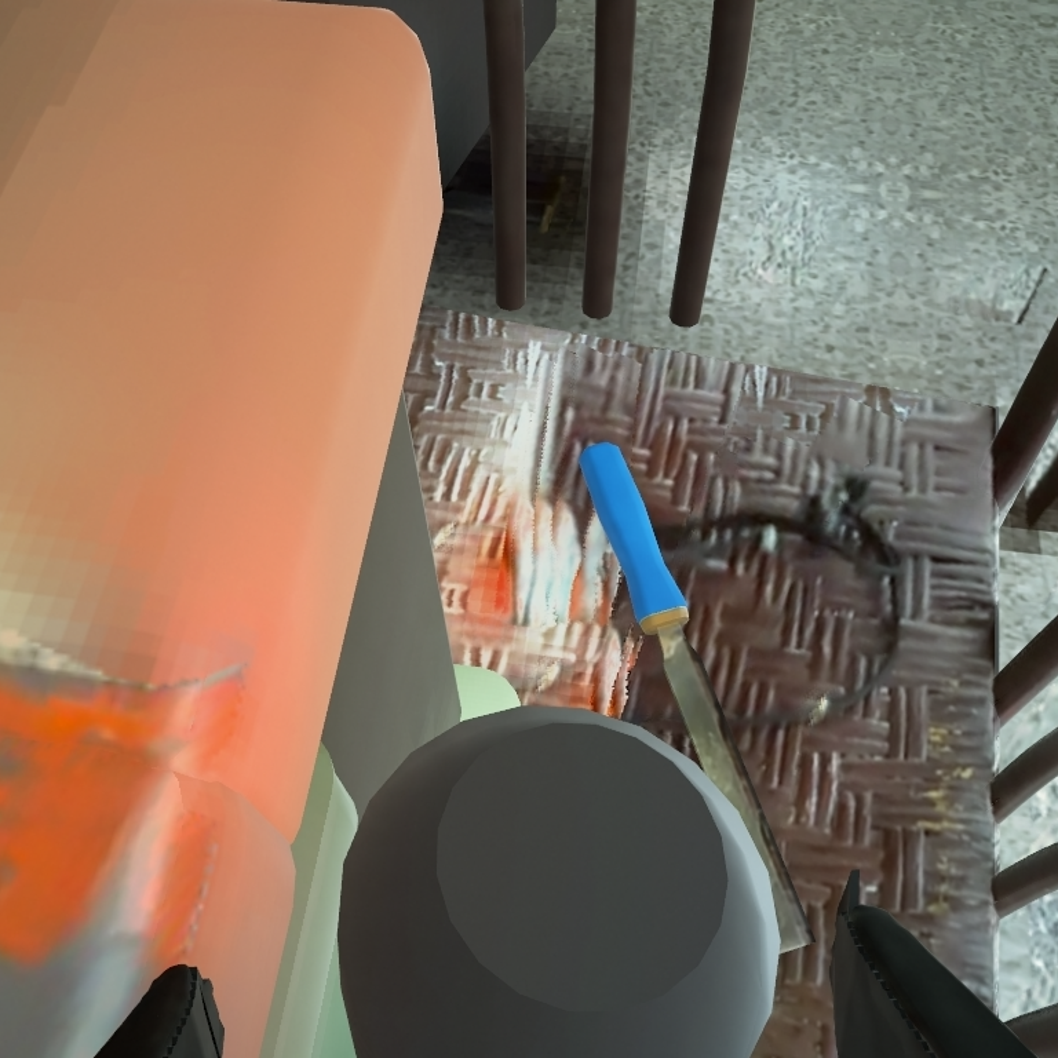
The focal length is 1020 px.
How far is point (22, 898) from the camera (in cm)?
9.7
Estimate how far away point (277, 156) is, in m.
0.14
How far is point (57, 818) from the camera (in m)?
0.10
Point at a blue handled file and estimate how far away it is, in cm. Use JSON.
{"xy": [624, 513], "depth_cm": 47.9}
